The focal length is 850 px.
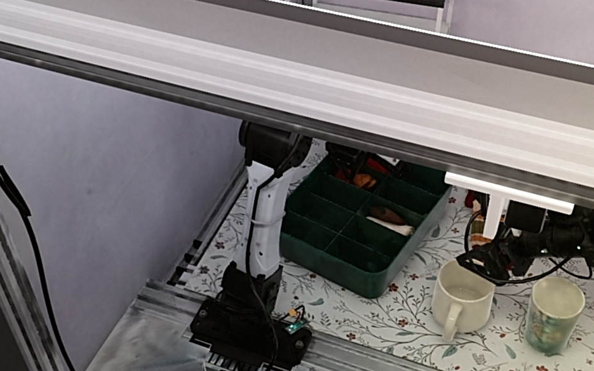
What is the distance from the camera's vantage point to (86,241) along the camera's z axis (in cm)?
129.9

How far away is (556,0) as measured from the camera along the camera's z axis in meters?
1.696

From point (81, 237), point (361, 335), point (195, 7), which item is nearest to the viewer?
point (195, 7)

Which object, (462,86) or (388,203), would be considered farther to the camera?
(388,203)

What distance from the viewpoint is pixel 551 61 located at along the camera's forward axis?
0.625 metres

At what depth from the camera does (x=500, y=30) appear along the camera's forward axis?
1790 millimetres

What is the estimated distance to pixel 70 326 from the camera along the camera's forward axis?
1321 millimetres

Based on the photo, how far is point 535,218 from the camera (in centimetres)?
73.7

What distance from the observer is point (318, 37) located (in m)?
0.670

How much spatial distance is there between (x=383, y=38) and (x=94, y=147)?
706mm

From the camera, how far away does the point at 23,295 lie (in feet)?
3.742

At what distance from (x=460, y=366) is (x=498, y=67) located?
0.862m

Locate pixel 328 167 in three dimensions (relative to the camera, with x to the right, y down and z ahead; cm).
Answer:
(6.2, -3.5, 164.6)

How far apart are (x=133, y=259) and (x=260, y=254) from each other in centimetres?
27.6

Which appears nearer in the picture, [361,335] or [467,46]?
[467,46]

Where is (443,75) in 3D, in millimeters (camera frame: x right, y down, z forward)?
(112, -84, 649)

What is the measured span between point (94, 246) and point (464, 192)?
735 mm

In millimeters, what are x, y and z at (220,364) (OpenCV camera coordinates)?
(-126, 297, 1402)

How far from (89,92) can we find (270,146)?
0.878 ft

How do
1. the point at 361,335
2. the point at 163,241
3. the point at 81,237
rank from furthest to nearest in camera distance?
the point at 163,241 > the point at 361,335 > the point at 81,237

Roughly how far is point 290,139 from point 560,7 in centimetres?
78.7

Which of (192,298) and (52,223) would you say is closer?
(52,223)

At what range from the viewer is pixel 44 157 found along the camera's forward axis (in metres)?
1.138
